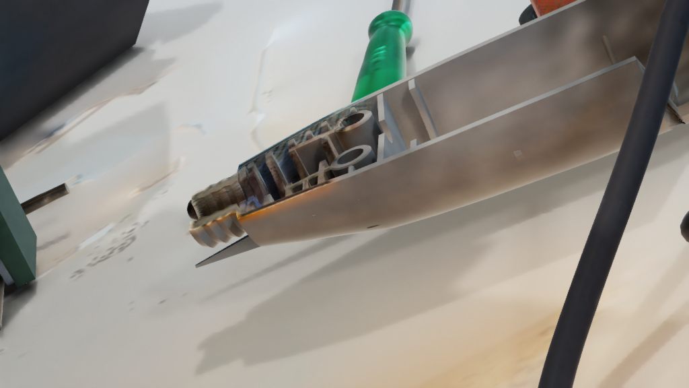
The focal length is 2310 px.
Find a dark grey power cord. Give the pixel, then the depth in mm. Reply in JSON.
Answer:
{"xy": [659, 60], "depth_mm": 392}

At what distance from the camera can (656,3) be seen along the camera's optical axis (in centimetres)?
47.4

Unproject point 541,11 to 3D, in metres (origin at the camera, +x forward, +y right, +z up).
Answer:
(0.530, 0.045, 0.042)

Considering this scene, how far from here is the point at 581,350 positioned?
1.208ft

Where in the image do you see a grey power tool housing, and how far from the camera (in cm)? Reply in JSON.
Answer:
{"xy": [574, 62], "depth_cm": 47.7}

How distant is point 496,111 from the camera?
478 millimetres

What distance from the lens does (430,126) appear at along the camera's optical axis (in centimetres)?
47.5

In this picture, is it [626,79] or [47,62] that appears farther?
[47,62]

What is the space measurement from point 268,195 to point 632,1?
0.281 feet

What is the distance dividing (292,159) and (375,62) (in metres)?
0.073

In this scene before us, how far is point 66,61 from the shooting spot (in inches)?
27.08

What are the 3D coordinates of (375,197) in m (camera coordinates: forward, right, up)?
(0.446, 0.006, -0.001)

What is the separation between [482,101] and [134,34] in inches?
9.93

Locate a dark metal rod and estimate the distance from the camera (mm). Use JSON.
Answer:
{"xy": [53, 194], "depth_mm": 578}

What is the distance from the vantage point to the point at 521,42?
0.478 meters

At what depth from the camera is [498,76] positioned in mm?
479

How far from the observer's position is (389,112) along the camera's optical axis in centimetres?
47.7

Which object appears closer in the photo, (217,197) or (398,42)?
(217,197)

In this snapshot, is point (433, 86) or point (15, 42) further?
point (15, 42)

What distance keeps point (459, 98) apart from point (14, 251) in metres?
0.125

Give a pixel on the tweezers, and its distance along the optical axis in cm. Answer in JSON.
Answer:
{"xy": [230, 251], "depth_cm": 49.4}
